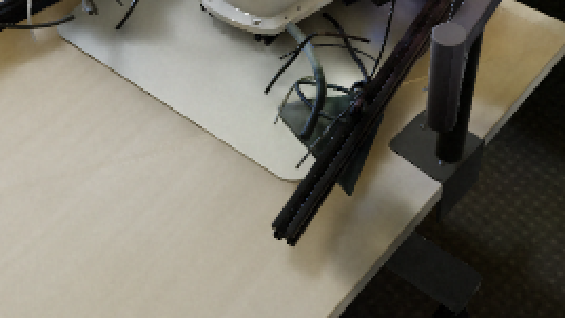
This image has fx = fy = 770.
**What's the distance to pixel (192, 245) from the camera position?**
about 830mm

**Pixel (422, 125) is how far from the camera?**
about 895mm

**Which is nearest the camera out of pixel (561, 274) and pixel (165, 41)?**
pixel (165, 41)

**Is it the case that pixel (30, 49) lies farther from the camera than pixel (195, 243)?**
yes

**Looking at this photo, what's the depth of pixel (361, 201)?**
about 845mm

